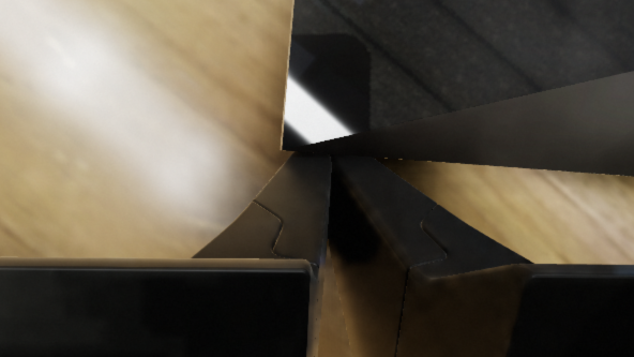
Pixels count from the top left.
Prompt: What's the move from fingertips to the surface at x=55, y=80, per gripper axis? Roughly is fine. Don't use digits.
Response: Left six centimetres / up one centimetre / forward one centimetre

